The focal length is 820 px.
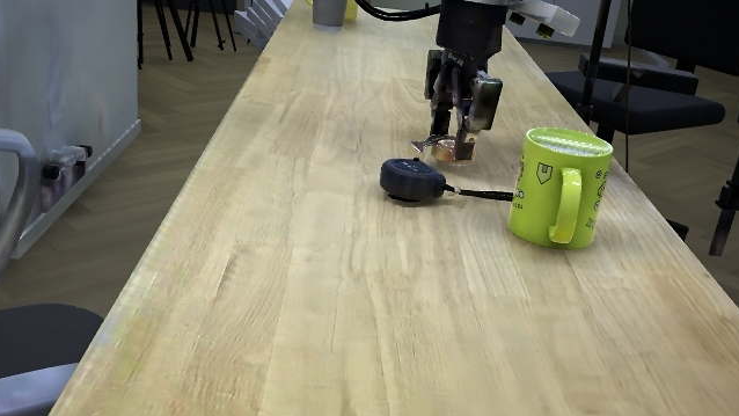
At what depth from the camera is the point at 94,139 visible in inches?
100.41

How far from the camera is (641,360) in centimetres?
60.6

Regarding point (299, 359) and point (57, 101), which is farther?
point (57, 101)

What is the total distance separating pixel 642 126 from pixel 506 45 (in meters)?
0.602

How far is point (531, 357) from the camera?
0.593m

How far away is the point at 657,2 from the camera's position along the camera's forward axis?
2516 mm

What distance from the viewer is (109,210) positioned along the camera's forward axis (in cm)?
237.0

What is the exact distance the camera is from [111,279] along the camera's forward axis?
6.559ft

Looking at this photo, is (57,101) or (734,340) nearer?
(734,340)

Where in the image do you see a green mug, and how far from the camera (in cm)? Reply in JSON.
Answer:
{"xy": [566, 216], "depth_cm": 72.4}

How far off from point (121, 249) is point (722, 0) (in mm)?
1821

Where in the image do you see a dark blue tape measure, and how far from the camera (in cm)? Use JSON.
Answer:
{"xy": [416, 180], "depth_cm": 82.4}

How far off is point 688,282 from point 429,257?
0.792ft

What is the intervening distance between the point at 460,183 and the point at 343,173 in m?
0.132

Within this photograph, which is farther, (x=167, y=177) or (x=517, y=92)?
(x=167, y=177)

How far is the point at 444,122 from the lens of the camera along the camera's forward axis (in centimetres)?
97.8

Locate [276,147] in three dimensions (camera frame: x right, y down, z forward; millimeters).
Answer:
(-109, -71, 959)

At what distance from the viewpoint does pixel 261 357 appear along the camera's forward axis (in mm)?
555

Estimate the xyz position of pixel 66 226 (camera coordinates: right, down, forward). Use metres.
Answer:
(-0.828, 0.051, 2.242)
